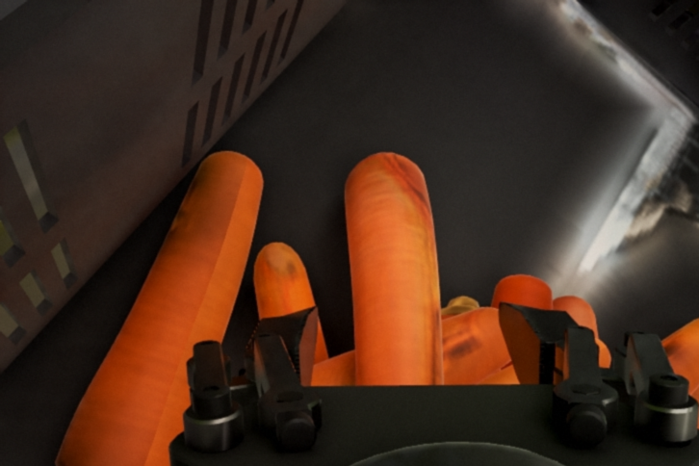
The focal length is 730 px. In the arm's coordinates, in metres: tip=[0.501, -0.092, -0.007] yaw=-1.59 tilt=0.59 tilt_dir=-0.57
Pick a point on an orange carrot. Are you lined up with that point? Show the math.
Orange carrot: at (401, 198)
Spot straight below the gripper: (398, 318)
Gap right in the picture ~ 0.014 m
Gap up in the picture ~ 0.054 m
Picture right, in the arm's axes = (cos(yaw), sin(yaw)) = (cos(-1.59), sin(-1.59)) = (-0.019, -1.000)
Picture up, in the arm's axes = (-sin(yaw), cos(yaw)) = (1.000, -0.019)
Move = gap right * picture right + gap up * picture up = 0.014 * (-0.019, -1.000) + 0.054 * (1.000, -0.019) = (0.054, -0.015) m
Goal = tip + move = (0.501, -0.092) + (0.054, -0.015) = (0.555, -0.107) m
Length of the move = sqrt(0.054**2 + (-0.015)**2) = 0.056 m
Lined up (within 0.02 m)? 0.056 >= 0.02, so no
